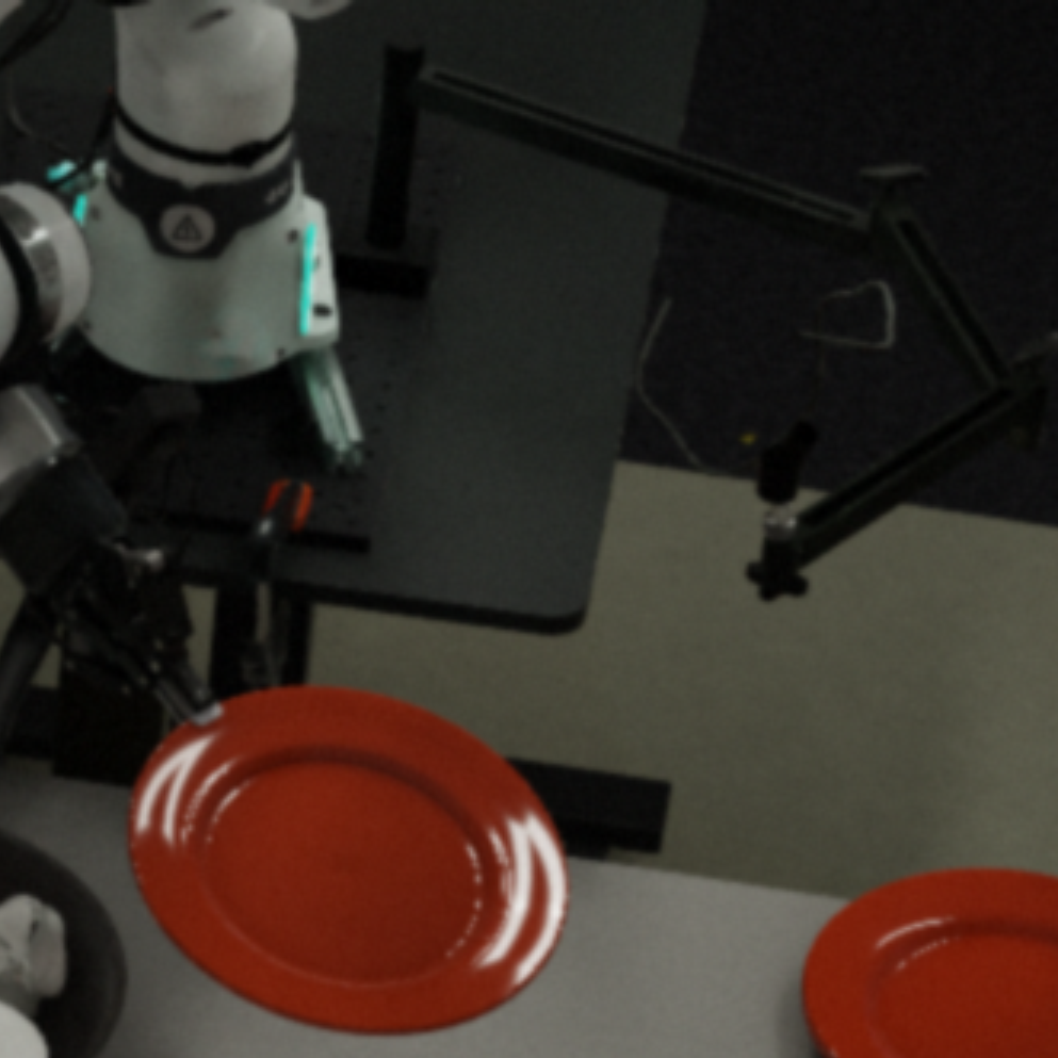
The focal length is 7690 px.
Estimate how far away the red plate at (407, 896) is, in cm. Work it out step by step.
Physical size ~ 25.9 cm
Edges: (131, 861), (565, 861)
Size in the image = 565 - 131 = 434 px
Depth = focal length * physical size / size in the image = 7690 * 25.9 / 434 = 458.9 cm
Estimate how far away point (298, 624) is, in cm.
613.8
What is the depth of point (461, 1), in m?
5.330
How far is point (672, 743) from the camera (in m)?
6.425
